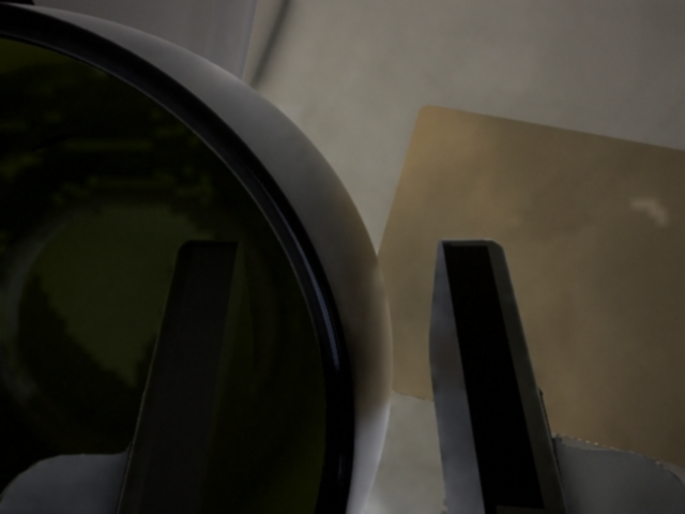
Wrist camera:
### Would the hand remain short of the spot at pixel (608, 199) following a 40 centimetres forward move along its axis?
nope

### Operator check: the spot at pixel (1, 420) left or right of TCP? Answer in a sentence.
The side of the gripper that the spot at pixel (1, 420) is on is the left.

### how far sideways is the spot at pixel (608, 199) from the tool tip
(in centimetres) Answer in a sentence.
Centering the tool tip on the spot at pixel (608, 199) calls for a sideways translation of 10.1 centimetres right.

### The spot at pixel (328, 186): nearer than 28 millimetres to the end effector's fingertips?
yep

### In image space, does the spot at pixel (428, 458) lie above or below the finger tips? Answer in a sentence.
The spot at pixel (428, 458) appears below the finger tips in the picture.

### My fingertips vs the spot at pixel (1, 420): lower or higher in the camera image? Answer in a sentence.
In the camera image, the fingertips appear higher than the spot at pixel (1, 420).

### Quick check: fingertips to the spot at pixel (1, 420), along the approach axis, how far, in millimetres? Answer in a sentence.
Counting only the direction the gripper points, the spot at pixel (1, 420) is ahead of the jaw tips by 35 millimetres.

